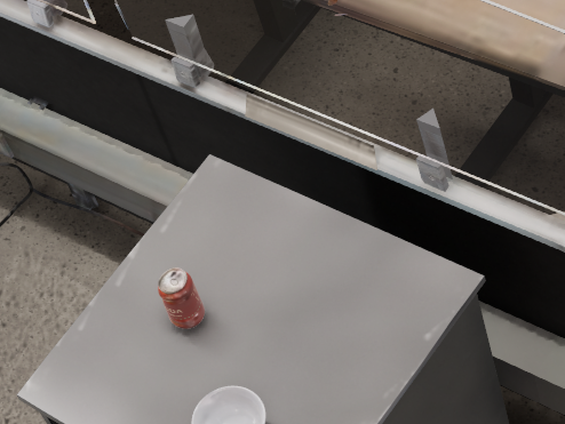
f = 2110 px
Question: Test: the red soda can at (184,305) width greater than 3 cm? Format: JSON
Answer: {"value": true}

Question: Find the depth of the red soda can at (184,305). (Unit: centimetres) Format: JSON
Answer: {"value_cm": 374}

